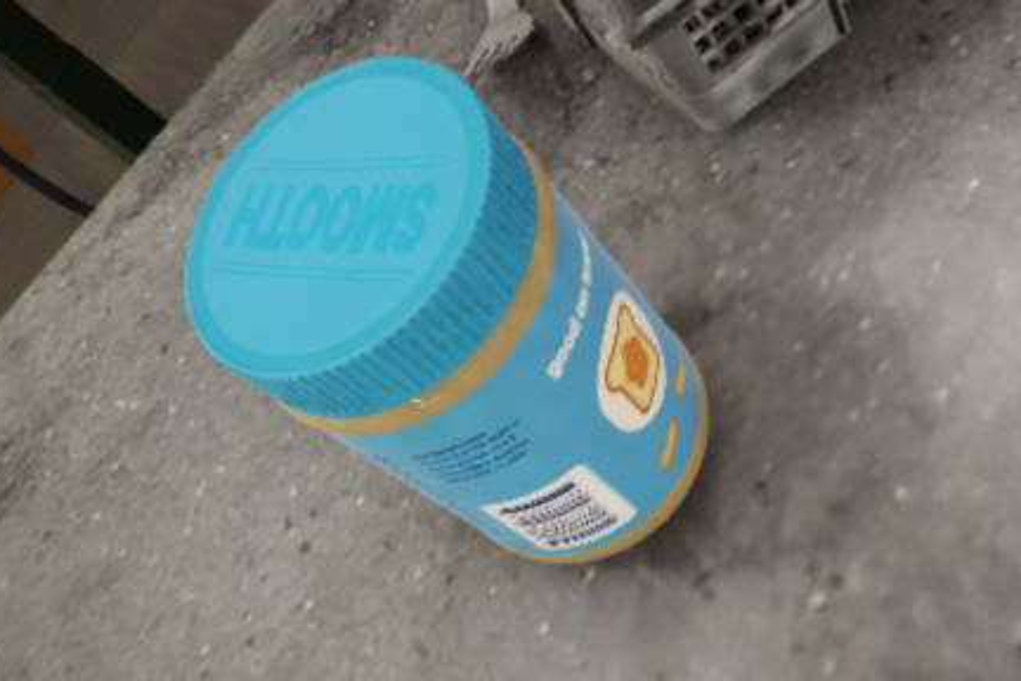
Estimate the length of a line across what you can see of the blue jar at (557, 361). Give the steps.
Actual span ≈ 6.6 cm
Endpoints: (435, 501), (630, 280)
Span in the image = sqrt((630 - 435)^2 + (501 - 280)^2) = 295 px
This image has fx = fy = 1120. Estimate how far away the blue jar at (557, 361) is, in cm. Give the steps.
Distance = focal length * actual span / span in the image = 1120 * 6.6 / 295 = 25.1 cm
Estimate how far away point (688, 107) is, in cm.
32.5
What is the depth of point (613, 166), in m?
0.347
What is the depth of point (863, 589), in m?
0.256
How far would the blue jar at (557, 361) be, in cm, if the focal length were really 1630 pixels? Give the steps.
Distance = focal length * actual span / span in the image = 1630 * 6.6 / 295 = 36.5 cm
